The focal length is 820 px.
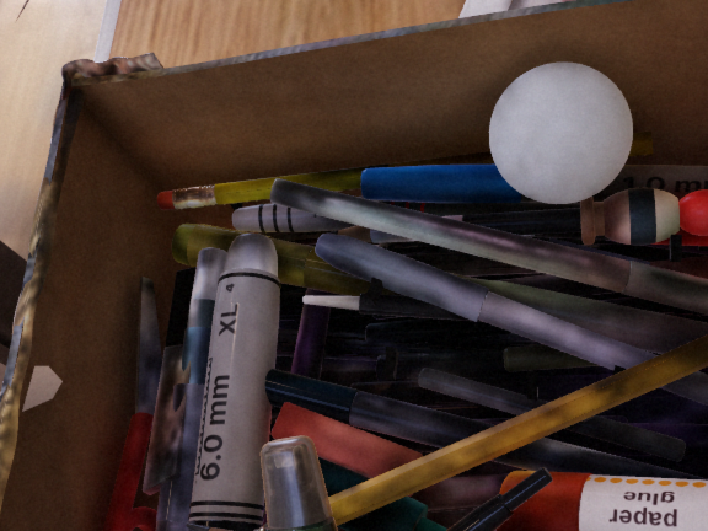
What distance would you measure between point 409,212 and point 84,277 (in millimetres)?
103

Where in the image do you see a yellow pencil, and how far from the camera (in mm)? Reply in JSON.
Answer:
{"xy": [451, 456], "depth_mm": 216}

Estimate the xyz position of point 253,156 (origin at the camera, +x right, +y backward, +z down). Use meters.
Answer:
(-0.035, -0.286, -0.038)

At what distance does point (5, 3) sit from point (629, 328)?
5.563 feet

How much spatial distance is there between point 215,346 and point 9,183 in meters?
1.303

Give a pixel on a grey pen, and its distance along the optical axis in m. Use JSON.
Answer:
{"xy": [481, 300], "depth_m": 0.242}

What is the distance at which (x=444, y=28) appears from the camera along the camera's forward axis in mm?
225

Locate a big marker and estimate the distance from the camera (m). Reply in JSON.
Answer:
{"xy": [236, 476], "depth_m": 0.230}

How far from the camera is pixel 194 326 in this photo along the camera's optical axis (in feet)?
0.851

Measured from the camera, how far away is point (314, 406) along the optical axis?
239 mm

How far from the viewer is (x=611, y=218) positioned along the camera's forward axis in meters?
0.234

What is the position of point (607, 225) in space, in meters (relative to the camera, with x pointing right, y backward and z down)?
(0.073, -0.235, -0.012)

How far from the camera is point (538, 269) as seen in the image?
239 mm

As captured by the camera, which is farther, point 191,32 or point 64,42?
point 64,42

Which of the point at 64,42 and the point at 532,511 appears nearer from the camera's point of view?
the point at 532,511

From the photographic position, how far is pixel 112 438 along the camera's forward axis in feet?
0.870

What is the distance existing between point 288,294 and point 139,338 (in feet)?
0.174

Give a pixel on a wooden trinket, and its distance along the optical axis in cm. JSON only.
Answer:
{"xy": [641, 210], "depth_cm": 23.0}

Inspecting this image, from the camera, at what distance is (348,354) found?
277mm

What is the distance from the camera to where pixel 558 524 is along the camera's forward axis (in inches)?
8.07

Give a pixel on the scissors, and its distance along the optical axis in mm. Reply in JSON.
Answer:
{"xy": [149, 323], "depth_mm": 278}

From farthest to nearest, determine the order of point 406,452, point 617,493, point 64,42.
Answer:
point 64,42 > point 406,452 > point 617,493
